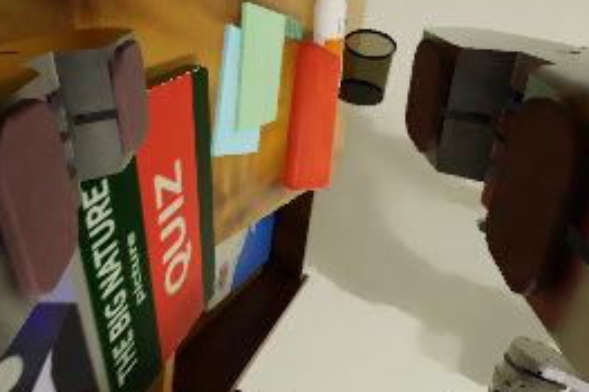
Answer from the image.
Measured across, the red glasses case near 316,157 comes to 0.055 m.
The longest side of the red glasses case near 316,157 is approximately 0.163 m.
